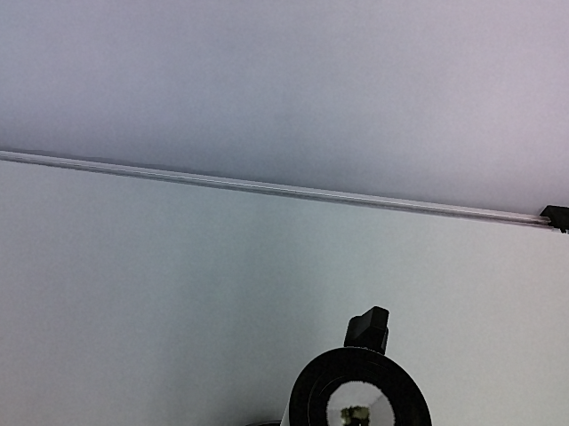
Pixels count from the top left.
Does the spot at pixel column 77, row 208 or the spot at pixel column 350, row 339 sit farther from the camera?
the spot at pixel column 77, row 208
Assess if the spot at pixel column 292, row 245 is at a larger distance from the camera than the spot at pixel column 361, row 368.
yes
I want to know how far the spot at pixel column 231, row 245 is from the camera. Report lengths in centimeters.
35.5 cm
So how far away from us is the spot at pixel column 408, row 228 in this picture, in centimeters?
38.9 cm
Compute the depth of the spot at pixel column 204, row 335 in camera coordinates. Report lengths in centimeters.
30.1 cm
